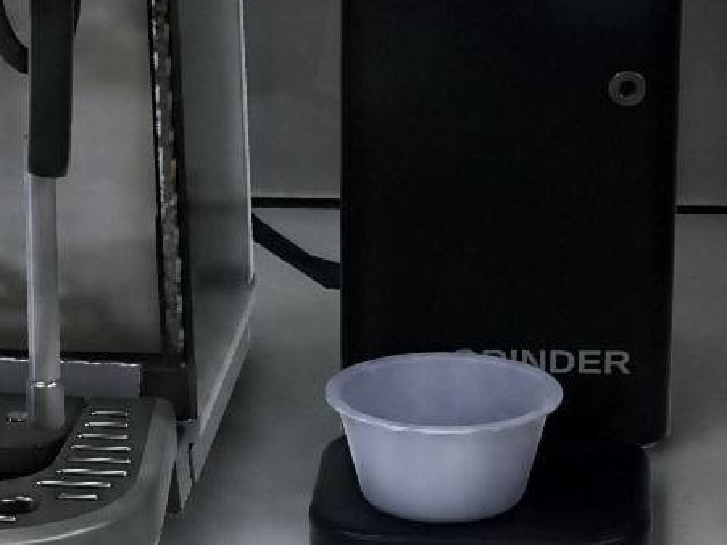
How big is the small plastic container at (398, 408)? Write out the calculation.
Real size ≈ 6.3 cm
Edge pixels: (346, 436), (541, 436)
Size in the image = 541 - 346 = 195 px
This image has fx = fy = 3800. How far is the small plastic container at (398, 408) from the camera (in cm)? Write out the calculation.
Distance from the camera = focal length × real size / size in the image = 3800 × 6.3 / 195 = 122.8 cm
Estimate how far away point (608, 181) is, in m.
1.296
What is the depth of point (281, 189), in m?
1.618
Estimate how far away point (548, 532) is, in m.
1.221
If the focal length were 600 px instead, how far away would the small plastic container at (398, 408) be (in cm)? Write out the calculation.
Distance from the camera = focal length × real size / size in the image = 600 × 6.3 / 195 = 19.4 cm
